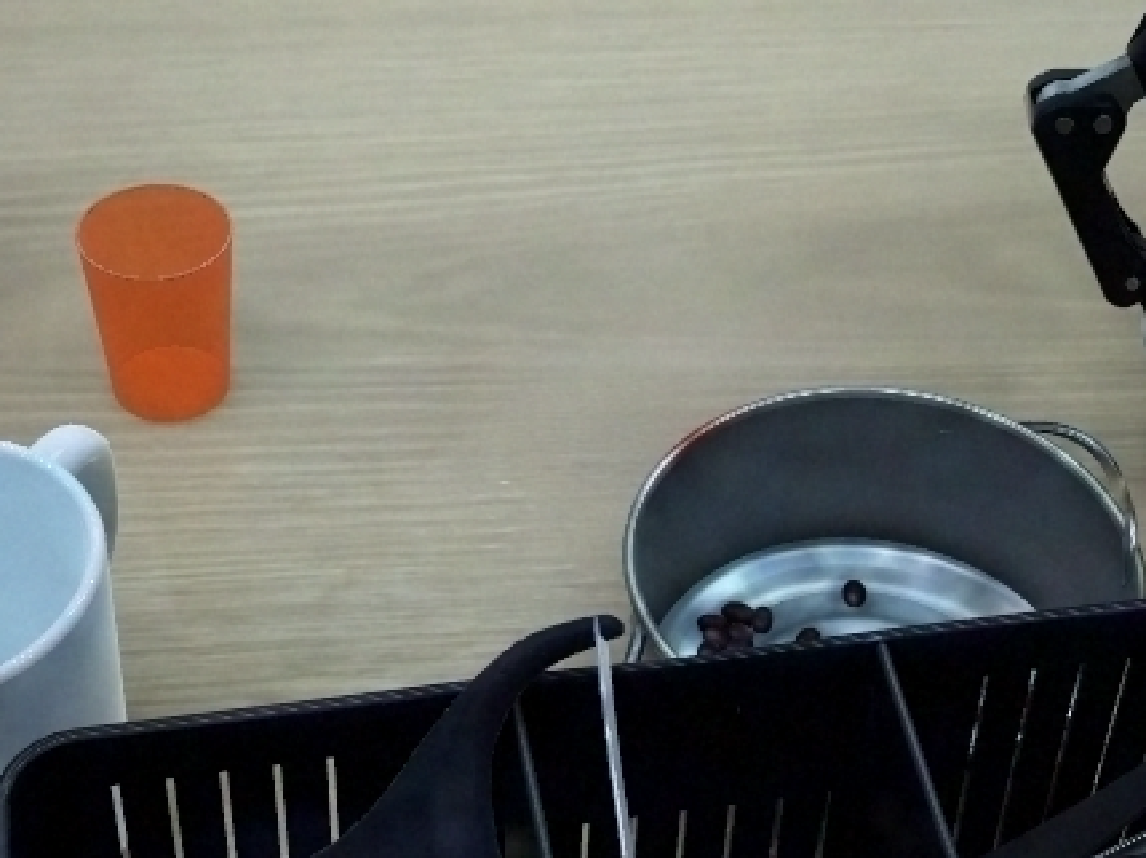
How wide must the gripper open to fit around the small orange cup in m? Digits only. 0.035
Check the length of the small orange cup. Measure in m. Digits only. 0.063
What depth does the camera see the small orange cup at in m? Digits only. 0.650
